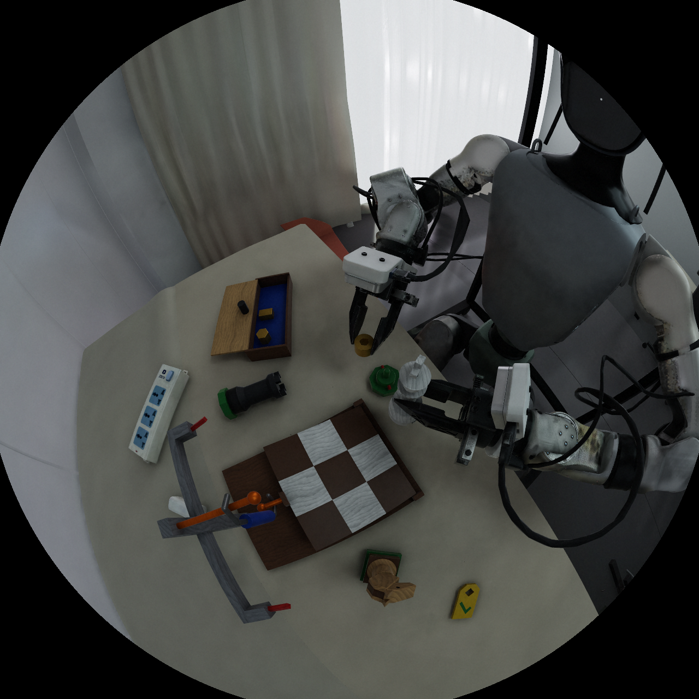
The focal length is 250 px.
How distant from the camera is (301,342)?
0.42 meters

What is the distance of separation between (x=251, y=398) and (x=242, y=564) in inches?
9.90

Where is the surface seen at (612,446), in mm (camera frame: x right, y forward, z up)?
(262, 136, -97)

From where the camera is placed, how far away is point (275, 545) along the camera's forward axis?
0.25 metres

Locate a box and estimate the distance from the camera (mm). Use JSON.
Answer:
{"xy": [242, 324], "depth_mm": 411}

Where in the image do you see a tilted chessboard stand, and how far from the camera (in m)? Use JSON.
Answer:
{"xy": [341, 478], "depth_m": 0.278}

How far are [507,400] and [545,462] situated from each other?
0.10 m

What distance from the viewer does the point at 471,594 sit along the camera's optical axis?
19.2 cm

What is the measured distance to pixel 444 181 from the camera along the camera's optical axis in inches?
12.06

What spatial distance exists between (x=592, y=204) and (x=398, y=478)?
0.39m

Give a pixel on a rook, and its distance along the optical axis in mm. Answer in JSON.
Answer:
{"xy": [246, 397], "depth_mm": 338}

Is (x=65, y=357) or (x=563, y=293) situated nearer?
(x=563, y=293)

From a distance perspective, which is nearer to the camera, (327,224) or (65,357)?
(65,357)

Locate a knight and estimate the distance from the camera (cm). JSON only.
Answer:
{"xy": [388, 582], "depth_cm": 16.5}

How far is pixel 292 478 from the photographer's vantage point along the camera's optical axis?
0.27m

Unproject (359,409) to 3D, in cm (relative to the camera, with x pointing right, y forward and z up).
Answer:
(1.3, 34.2, -8.3)

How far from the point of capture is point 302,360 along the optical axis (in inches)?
15.95

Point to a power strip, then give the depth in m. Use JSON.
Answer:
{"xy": [154, 404], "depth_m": 0.334}

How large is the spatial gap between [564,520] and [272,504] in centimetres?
145.9

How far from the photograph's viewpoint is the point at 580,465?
15.3cm

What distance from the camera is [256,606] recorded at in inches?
5.14

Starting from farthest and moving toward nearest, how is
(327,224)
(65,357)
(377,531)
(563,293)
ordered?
(327,224) > (65,357) > (377,531) > (563,293)

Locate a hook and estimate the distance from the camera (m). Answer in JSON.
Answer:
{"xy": [251, 517], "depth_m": 0.164}
